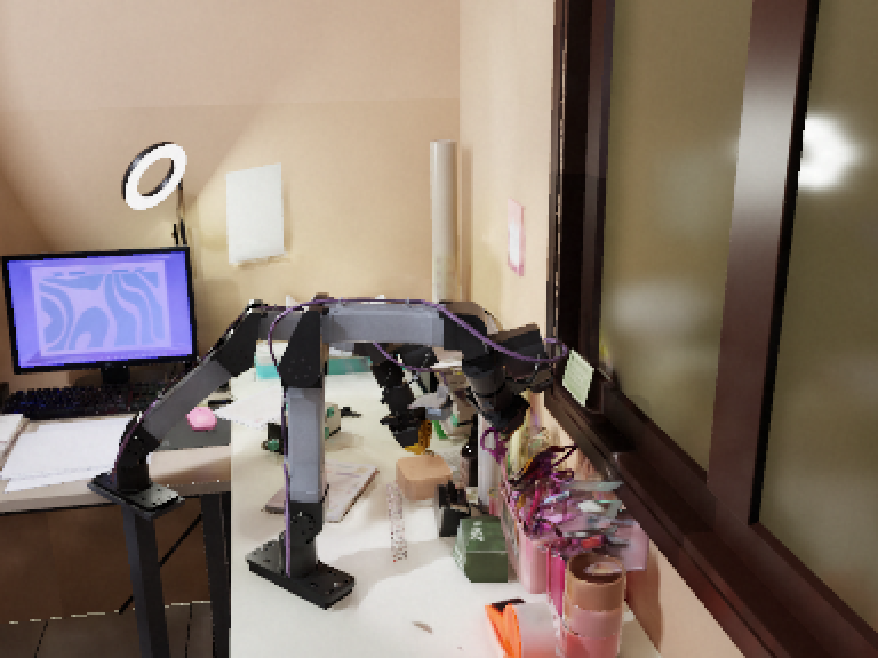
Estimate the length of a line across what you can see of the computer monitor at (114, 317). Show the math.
Real size ~ 45.1 cm
Edges: (7, 323), (196, 313)
Size in pixels = sqrt((196 - 7)**2 + (323 - 313)**2) = 189 px
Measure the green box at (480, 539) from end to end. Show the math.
Real size ~ 11.5 cm
Edges: (480, 516), (480, 582)
Size in pixels = 582 - 516 = 66 px
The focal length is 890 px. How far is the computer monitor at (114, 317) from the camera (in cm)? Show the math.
Depth = focal length * real size / size in pixels = 890 * 45.1 / 189 = 212.4 cm
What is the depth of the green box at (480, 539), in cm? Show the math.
Depth = focal length * real size / size in pixels = 890 * 11.5 / 66 = 155.1 cm
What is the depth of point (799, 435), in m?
1.005
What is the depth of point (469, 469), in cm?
175.9
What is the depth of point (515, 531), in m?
1.452
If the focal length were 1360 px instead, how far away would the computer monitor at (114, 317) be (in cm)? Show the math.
Depth = focal length * real size / size in pixels = 1360 * 45.1 / 189 = 324.5 cm
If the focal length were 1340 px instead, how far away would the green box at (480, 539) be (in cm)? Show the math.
Depth = focal length * real size / size in pixels = 1340 * 11.5 / 66 = 233.5 cm
